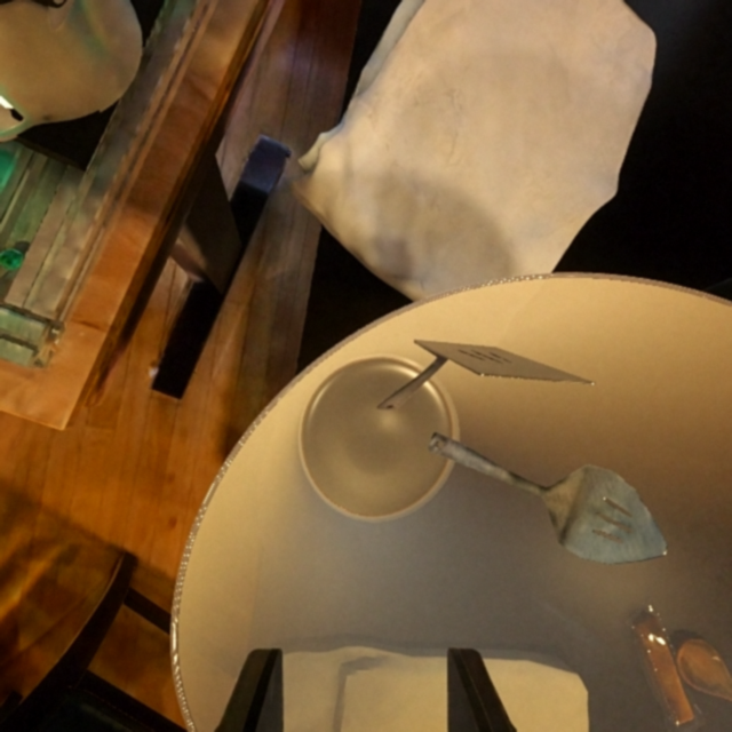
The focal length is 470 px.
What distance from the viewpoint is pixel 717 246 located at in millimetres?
539

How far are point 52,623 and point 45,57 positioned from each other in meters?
1.224

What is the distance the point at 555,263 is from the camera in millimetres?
471

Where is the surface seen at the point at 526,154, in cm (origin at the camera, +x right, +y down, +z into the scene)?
(16.1, -21.2, 47.0)

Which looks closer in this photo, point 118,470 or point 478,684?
point 478,684

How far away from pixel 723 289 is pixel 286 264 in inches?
37.93

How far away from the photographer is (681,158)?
0.532 m

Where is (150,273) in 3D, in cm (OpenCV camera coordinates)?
(-21.5, -9.2, 46.7)

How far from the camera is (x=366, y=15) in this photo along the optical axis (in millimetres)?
468

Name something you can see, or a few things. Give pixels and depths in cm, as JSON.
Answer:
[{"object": "metal utensil", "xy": [508, 360], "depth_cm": 23.5}, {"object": "pie server", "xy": [570, 509], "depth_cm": 30.3}]

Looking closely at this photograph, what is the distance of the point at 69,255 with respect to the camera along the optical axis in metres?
0.389

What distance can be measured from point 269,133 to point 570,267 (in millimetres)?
964

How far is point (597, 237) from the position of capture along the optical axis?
1.677 ft

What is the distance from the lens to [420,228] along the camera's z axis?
46.0 centimetres

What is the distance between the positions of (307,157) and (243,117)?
36.68 inches

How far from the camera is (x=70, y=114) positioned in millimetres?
369

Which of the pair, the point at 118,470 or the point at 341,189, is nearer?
the point at 341,189

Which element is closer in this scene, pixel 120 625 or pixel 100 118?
pixel 100 118
